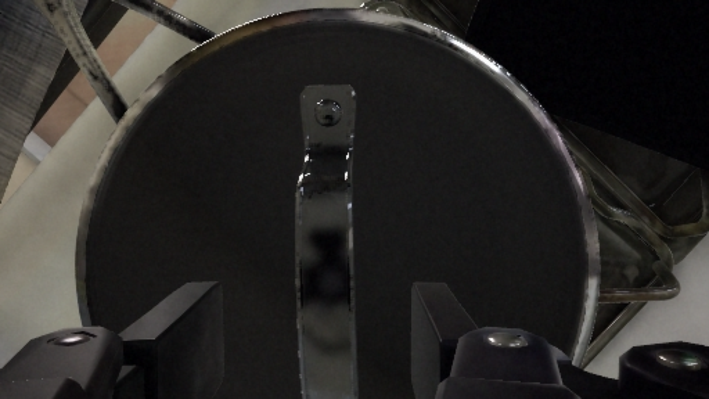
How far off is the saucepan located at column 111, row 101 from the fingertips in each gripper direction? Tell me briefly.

73 millimeters to the left, 55 millimeters up and 70 millimeters forward.

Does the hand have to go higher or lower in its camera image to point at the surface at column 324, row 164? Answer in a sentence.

The gripper should go up.

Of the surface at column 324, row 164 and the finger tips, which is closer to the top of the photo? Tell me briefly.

The surface at column 324, row 164 is closer to the top edge than the finger tips.

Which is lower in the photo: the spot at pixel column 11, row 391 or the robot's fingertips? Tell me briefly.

The spot at pixel column 11, row 391 is lower in the photo.

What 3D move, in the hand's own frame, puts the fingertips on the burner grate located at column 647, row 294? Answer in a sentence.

Go 152 millimeters to the right, 31 millimeters down and 147 millimeters forward.

